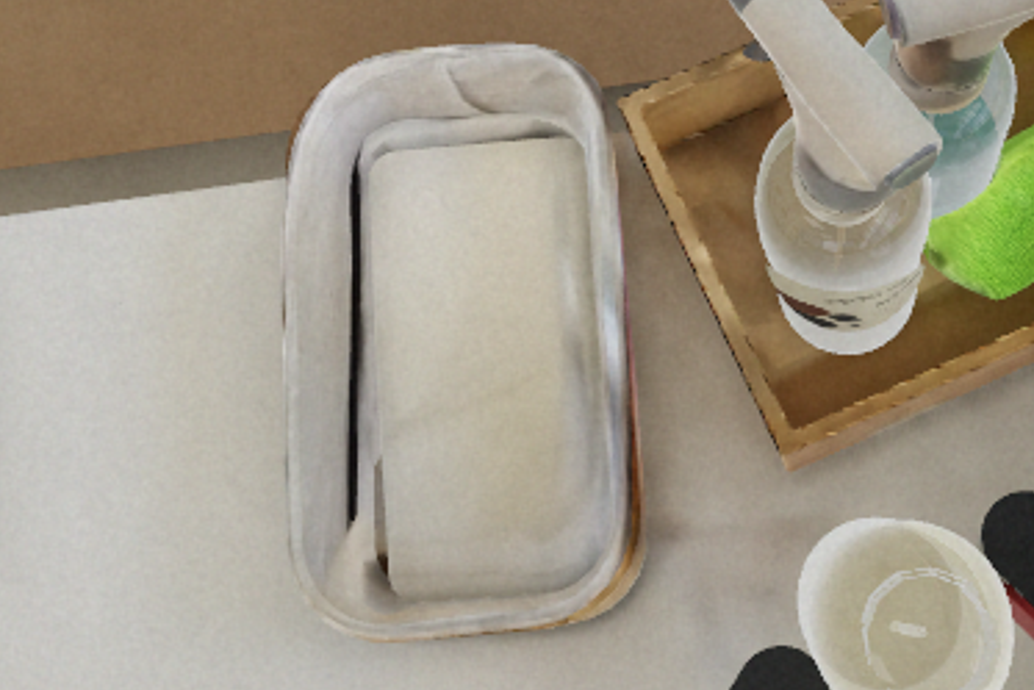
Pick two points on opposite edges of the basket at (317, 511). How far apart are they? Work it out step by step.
Actual size ≈ 22.6 cm
Edges: (430, 47), (475, 633)
Apparent size = √((475 - 430)² + (633 - 47)²) = 588 px
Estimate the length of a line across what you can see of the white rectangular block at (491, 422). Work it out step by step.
Actual size ≈ 18.3 cm
Edges: (471, 144), (504, 595)
Apparent size = √((504 - 471)² + (595 - 144)²) = 452 px
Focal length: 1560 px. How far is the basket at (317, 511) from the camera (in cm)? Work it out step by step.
Depth = focal length × actual size / apparent size = 1560 × 22.6 / 588 = 60.0 cm
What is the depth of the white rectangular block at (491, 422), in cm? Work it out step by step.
Depth = focal length × actual size / apparent size = 1560 × 18.3 / 452 = 63.2 cm
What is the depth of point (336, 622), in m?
0.57
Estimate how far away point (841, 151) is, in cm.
44.4
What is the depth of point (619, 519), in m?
0.58
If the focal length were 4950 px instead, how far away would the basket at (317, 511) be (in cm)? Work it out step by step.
Depth = focal length × actual size / apparent size = 4950 × 22.6 / 588 = 190.3 cm
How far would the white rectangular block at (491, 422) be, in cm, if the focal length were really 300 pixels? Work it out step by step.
Depth = focal length × actual size / apparent size = 300 × 18.3 / 452 = 12.1 cm
